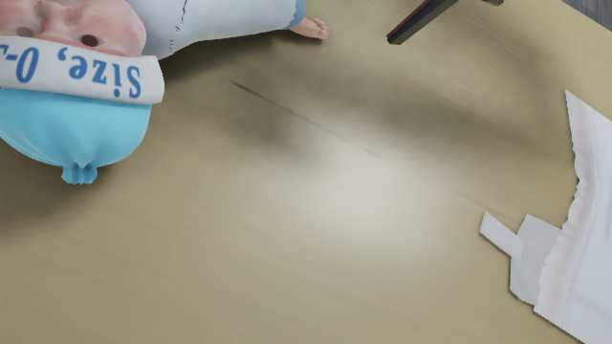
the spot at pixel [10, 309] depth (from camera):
301 millimeters
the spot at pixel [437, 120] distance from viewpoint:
500 millimeters
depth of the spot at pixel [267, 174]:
404 millimeters
